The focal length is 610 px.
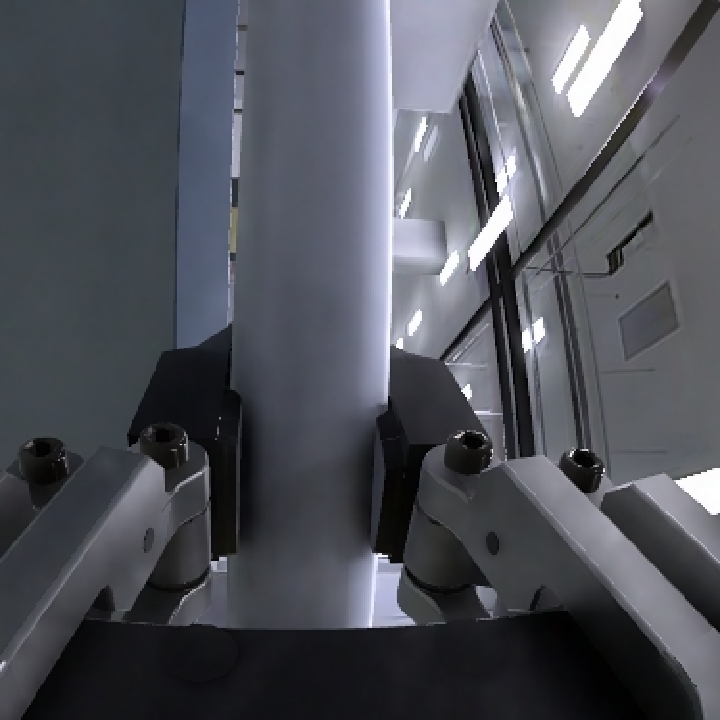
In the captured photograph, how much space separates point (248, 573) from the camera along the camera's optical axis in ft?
0.270

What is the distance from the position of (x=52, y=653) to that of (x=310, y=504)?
49 millimetres

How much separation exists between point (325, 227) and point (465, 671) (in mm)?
58

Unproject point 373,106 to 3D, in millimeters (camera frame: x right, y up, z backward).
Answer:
(3, 36, -83)

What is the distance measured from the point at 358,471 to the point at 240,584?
24 mm

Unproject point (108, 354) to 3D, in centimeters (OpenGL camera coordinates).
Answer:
(-8.1, 0.1, -18.6)

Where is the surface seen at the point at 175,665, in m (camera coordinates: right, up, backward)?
(-0.013, -0.022, -0.039)

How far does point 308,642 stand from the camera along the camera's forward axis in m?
0.043

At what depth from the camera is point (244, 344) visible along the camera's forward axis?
0.082 m

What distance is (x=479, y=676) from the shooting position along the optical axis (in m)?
0.041

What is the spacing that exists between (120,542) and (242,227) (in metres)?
0.049

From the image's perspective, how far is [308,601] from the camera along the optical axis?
82 mm

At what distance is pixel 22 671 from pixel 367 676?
0.024m

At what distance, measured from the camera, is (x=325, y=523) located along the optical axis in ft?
0.270

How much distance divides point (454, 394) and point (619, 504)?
36 millimetres

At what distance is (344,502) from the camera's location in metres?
0.083

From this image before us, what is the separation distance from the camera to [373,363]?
84 mm

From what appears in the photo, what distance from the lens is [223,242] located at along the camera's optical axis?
0.485 metres
